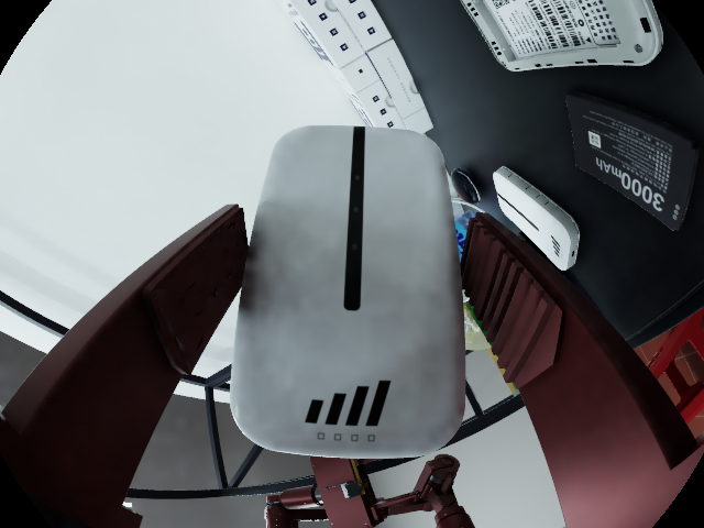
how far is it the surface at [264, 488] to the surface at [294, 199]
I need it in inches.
29.1 in
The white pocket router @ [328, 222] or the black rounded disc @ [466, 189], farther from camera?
The black rounded disc
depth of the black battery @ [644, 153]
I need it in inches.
2.5 in
